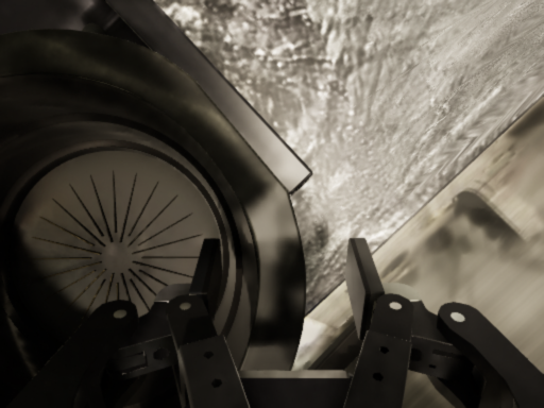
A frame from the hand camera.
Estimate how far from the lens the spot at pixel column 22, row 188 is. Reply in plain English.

Measured from the camera, the spot at pixel column 22, row 188 is 20.8 centimeters away.

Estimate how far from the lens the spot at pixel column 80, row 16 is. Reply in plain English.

Measured from the camera, the spot at pixel column 80, row 16 is 21.3 centimeters away.

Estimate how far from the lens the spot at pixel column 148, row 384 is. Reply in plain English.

Measured from the camera, the spot at pixel column 148, row 384 is 19.8 centimeters away.

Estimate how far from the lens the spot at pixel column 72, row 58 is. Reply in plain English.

Measured from the camera, the spot at pixel column 72, row 58 is 14.1 centimeters away.

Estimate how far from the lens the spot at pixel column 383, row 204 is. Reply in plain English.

Measured from the camera, the spot at pixel column 383, row 204 is 23.7 centimeters away.

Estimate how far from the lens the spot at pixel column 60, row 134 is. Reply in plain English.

Measured from the camera, the spot at pixel column 60, row 134 is 19.0 centimeters away.

